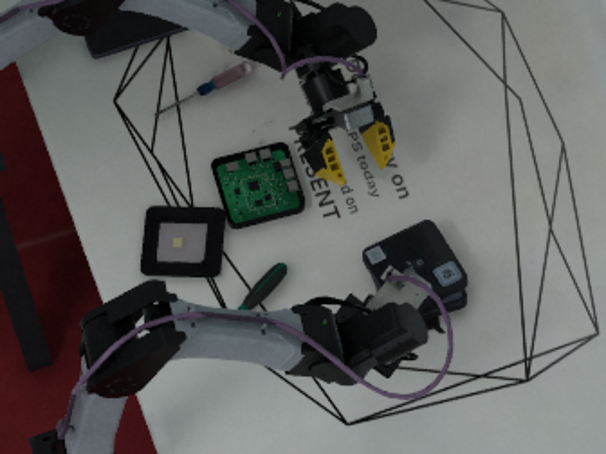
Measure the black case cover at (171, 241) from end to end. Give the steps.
True size ~ 11.0 cm
Edge pixels: (142, 240), (223, 243)
Apparent size = sqrt((223 - 142)**2 + (243 - 240)**2) = 81 px
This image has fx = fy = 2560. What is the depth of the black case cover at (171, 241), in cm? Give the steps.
Distance = focal length * true size / apparent size = 2560 * 11.0 / 81 = 347.7 cm
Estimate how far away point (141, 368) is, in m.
2.946
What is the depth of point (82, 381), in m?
2.968
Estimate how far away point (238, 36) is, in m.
3.328
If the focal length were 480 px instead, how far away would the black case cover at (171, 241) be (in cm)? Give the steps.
Distance = focal length * true size / apparent size = 480 * 11.0 / 81 = 65.2 cm
